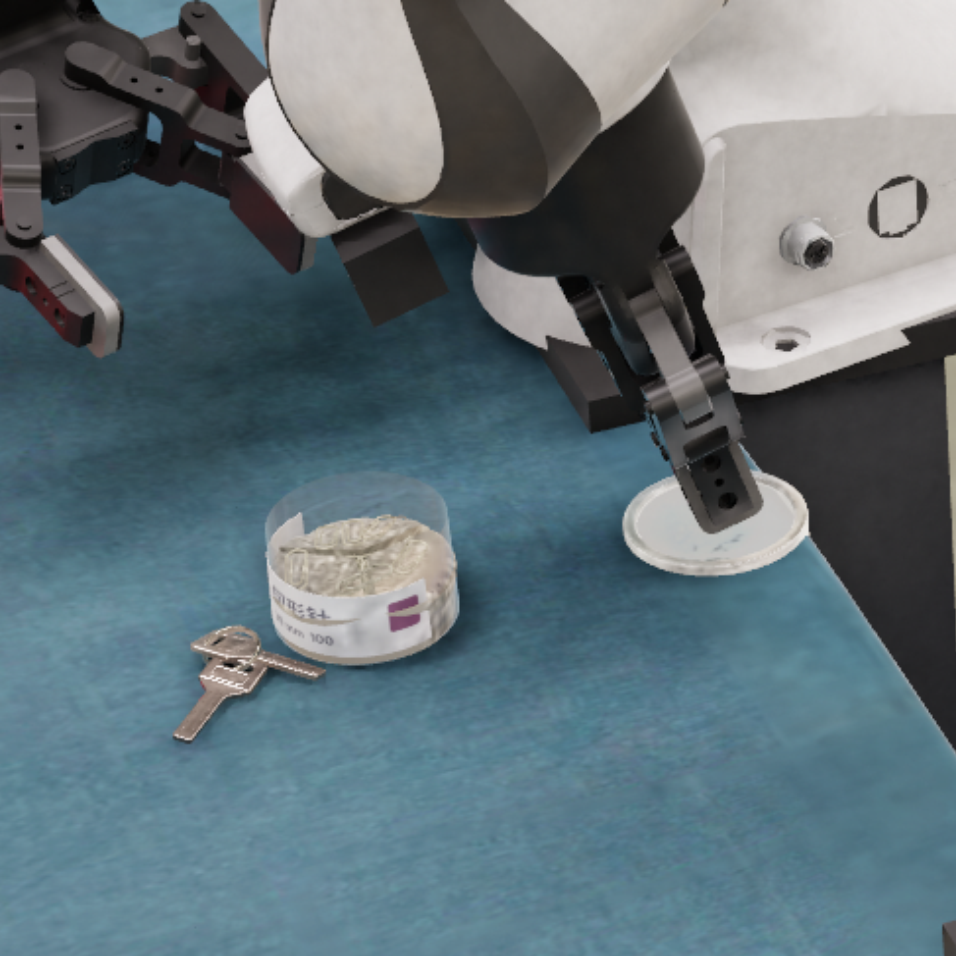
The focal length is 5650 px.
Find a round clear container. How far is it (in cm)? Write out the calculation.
Location: (401, 637)
Edges: (269, 580), (452, 556)
Size in the image = √((452 − 269)² + (580 − 556)²) = 185 px
True size ≈ 5.8 cm
Distance from the camera = focal length × true size / size in the image = 5650 × 5.8 / 185 = 177.1 cm
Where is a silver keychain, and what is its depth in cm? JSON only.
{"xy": [256, 660], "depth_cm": 176.8}
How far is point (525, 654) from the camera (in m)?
1.765
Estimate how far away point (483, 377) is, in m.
1.907
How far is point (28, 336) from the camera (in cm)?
195.6
